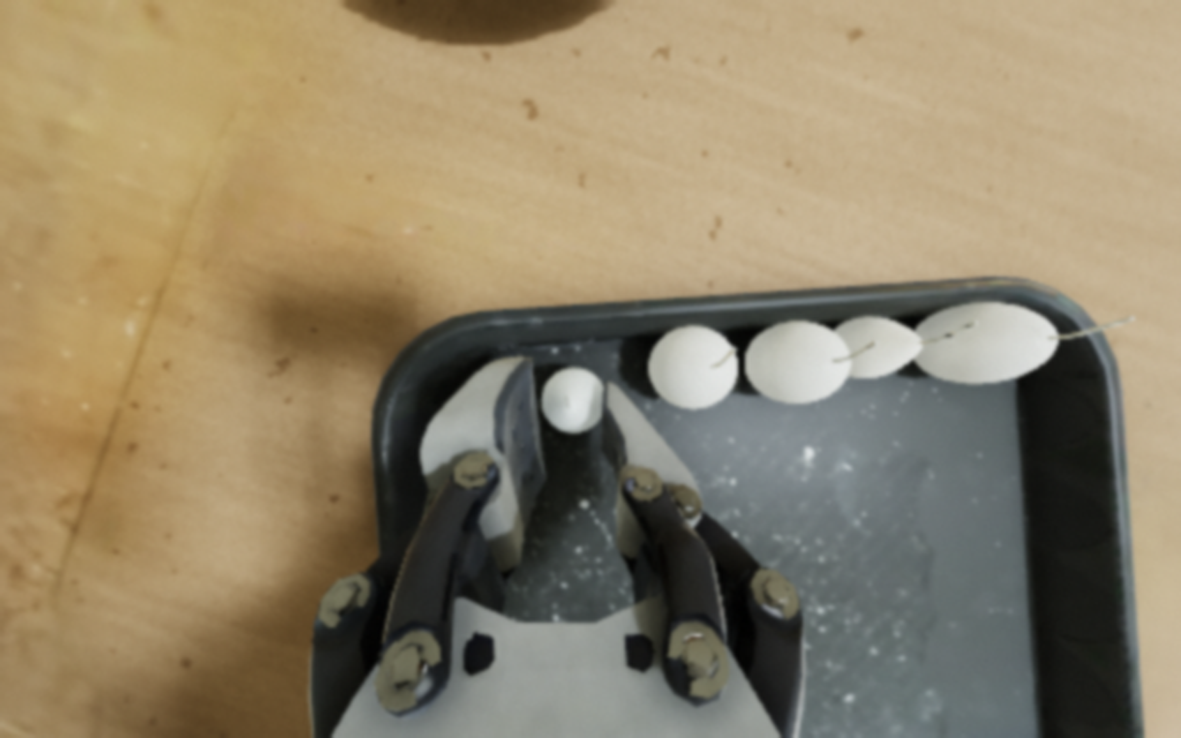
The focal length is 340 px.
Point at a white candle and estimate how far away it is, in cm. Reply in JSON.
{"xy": [704, 379], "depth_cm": 11.3}
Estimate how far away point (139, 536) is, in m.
0.15
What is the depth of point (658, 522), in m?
0.07
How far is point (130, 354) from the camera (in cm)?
15.3
